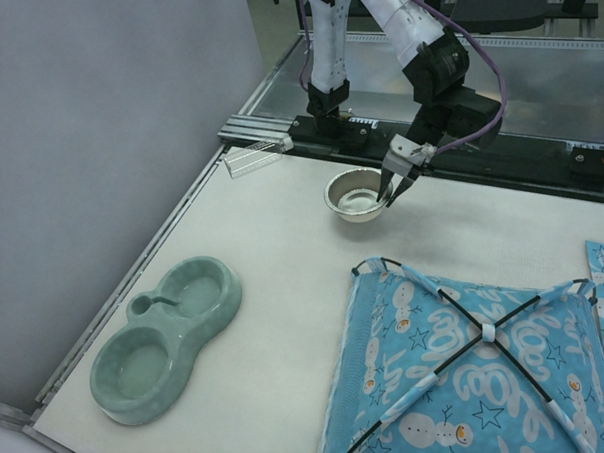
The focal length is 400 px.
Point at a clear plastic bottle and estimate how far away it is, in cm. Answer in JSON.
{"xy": [273, 152], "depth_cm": 92.4}
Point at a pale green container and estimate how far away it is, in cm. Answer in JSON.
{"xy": [150, 363], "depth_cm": 68.9}
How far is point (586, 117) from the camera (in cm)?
87.4
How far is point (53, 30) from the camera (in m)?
0.631
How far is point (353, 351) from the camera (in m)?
0.526
